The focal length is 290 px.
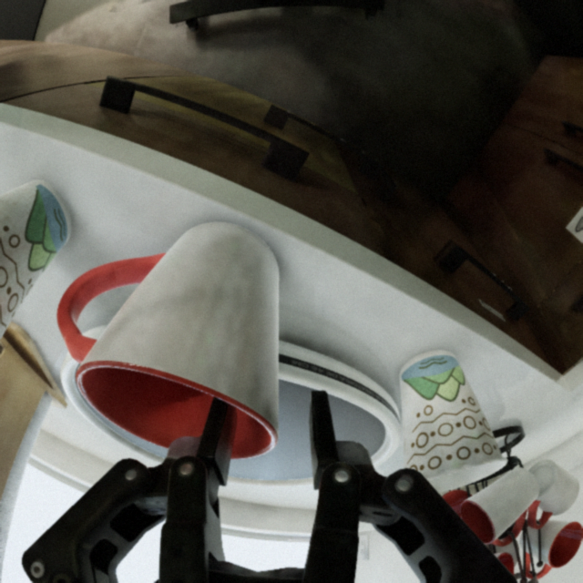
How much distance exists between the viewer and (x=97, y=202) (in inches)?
6.12

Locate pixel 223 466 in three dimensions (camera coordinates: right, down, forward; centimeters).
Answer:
(-2.5, 6.4, 9.0)

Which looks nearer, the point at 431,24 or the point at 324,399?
the point at 324,399

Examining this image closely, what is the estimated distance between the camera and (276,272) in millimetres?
170

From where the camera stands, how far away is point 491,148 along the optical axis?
699 millimetres

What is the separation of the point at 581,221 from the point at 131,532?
2.518 ft

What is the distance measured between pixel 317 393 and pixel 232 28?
1.039m

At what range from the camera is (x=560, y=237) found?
0.424m

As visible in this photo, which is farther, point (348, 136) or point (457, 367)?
point (348, 136)

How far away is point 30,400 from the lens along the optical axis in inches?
10.55

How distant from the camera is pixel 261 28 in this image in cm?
63.7

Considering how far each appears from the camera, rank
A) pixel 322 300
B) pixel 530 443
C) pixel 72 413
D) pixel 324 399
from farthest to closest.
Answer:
pixel 530 443 > pixel 72 413 > pixel 322 300 > pixel 324 399

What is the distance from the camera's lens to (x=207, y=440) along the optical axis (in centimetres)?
8.8

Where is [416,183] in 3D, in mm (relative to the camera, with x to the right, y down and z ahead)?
(467, -403, 956)

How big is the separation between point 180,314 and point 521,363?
0.345 m

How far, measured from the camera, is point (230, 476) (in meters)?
0.483

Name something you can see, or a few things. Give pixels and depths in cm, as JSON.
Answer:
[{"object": "cabinet door", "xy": [539, 240], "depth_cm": 48.0}, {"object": "paper cup", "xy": [430, 416], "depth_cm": 18.7}, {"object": "hanging mug", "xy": [549, 488], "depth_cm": 24.8}]

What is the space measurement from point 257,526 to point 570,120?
161.9cm
